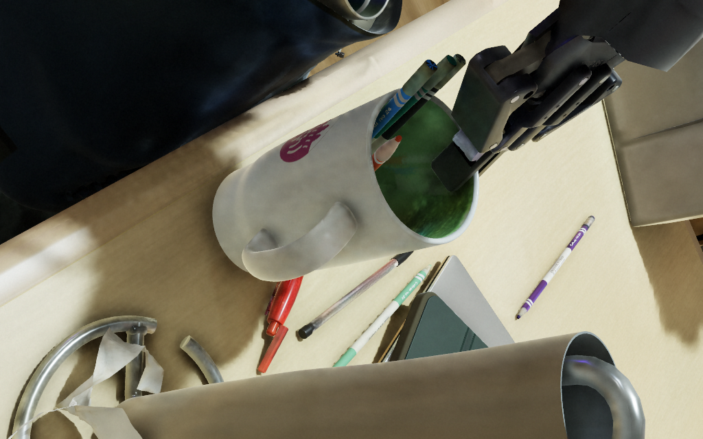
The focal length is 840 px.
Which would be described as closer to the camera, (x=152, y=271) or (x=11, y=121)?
(x=152, y=271)

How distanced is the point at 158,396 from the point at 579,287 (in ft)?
1.682

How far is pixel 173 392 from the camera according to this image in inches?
17.36

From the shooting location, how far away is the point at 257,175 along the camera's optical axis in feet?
1.602

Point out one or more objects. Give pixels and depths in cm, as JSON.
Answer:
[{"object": "red pen", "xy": [285, 293], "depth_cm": 56.1}, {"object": "green white pencil", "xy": [403, 295], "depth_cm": 64.7}, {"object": "blue writing utensil", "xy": [406, 89], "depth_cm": 42.1}, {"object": "red pencil", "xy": [384, 156], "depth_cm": 40.6}, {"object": "silver holder", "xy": [609, 380], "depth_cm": 25.9}, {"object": "purple white pencil", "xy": [566, 253], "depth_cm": 82.2}]

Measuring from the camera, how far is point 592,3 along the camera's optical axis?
0.372 metres

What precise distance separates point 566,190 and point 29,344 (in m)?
0.575

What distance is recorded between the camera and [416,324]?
61.6 cm

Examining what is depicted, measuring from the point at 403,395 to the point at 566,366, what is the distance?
68mm

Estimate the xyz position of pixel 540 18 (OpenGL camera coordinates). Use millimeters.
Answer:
(200, 213, -892)

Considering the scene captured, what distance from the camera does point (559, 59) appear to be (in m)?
0.385

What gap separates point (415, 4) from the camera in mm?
2038

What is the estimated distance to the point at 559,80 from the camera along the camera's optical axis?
1.341ft

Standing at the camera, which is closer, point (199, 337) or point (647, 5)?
point (647, 5)

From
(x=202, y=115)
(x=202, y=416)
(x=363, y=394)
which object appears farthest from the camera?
(x=202, y=115)

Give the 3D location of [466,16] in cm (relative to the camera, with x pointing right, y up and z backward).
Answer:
(10.9, 19.2, -79.6)

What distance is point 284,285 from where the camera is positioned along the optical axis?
565mm

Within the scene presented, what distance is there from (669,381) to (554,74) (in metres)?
0.637
